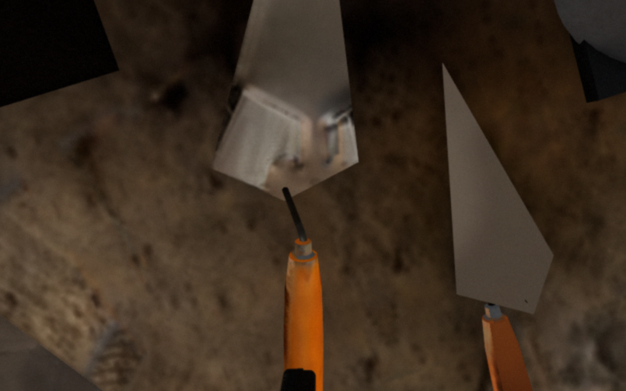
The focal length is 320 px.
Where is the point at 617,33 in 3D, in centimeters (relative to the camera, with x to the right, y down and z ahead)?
(22.1, -11.8, 21.6)

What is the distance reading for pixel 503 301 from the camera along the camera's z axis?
0.227m

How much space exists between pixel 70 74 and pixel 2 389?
0.767 ft

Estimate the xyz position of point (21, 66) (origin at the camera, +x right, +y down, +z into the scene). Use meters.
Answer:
(-0.178, -0.080, 0.194)

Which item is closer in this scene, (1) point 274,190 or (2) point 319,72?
(2) point 319,72

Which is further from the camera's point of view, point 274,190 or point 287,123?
point 274,190

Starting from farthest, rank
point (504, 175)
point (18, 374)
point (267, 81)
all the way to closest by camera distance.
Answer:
1. point (18, 374)
2. point (504, 175)
3. point (267, 81)

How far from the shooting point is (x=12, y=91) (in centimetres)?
22.1

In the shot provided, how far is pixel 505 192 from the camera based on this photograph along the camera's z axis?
0.228 m

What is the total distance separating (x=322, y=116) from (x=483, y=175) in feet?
0.419

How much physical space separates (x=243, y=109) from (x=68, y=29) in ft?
0.372

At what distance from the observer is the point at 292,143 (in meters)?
0.230

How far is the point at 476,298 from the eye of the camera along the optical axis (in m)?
0.232

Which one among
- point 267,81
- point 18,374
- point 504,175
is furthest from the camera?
point 18,374

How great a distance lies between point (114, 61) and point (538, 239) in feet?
1.105

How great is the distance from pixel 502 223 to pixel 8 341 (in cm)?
38.3

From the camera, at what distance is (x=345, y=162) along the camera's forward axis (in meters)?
0.247

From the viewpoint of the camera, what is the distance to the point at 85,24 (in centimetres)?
21.2

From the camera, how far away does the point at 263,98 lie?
0.689ft

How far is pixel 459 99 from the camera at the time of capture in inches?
9.30

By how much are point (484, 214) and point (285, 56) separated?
181 mm

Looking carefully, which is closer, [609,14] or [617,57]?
[609,14]

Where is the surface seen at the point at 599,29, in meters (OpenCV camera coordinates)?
(0.211, -0.124, 0.220)
